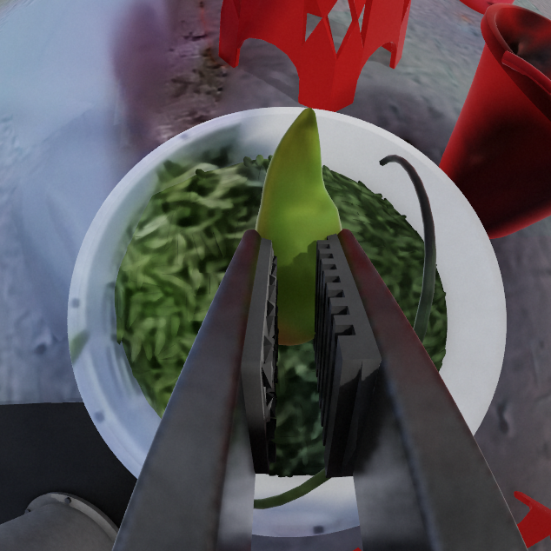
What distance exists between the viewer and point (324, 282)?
5.0 cm

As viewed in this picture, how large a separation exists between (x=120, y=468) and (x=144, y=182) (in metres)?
0.401

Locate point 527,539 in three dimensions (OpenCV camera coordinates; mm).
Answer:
(333, 354, 274)

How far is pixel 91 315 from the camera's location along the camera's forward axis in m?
0.283

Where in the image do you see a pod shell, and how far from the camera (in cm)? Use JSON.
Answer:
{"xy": [294, 187], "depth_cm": 5.9}

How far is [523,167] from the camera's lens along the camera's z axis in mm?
333

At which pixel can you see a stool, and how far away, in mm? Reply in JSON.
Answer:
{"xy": [322, 71], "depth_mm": 560}

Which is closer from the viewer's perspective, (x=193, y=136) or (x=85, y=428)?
(x=193, y=136)

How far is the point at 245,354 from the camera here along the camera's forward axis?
0.036 metres

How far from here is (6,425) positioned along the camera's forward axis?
42.4 centimetres

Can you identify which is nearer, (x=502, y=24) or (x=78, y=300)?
(x=78, y=300)

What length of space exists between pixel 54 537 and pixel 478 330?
55.1 cm

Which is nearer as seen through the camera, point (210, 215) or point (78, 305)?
point (78, 305)

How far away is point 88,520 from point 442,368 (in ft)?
1.727

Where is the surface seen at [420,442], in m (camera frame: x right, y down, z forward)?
(0.011, 0.013, 0.023)

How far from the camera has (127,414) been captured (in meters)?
0.268

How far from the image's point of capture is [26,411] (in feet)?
1.424

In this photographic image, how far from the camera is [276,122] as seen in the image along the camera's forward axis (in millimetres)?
338

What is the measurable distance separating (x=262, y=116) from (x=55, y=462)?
57.4cm
